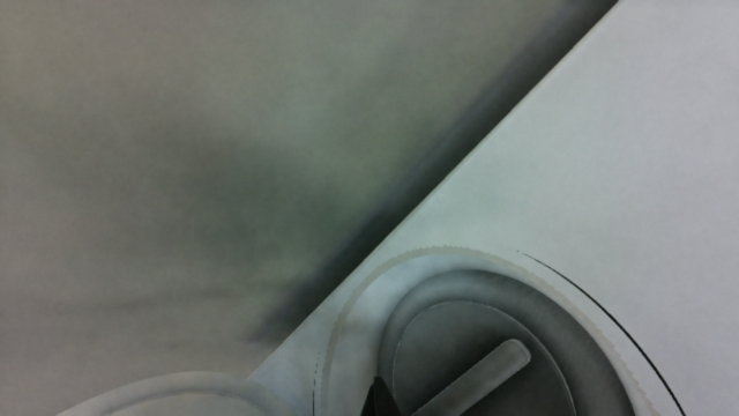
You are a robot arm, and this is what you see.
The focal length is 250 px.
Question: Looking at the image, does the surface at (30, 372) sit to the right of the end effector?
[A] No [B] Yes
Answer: A

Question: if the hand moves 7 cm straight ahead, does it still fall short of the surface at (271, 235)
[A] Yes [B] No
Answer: B

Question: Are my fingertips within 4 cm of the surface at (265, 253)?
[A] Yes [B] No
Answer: B

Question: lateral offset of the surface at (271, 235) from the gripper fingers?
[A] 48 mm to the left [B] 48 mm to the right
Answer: A

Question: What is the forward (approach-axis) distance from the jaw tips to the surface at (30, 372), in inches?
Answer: 0.3 in

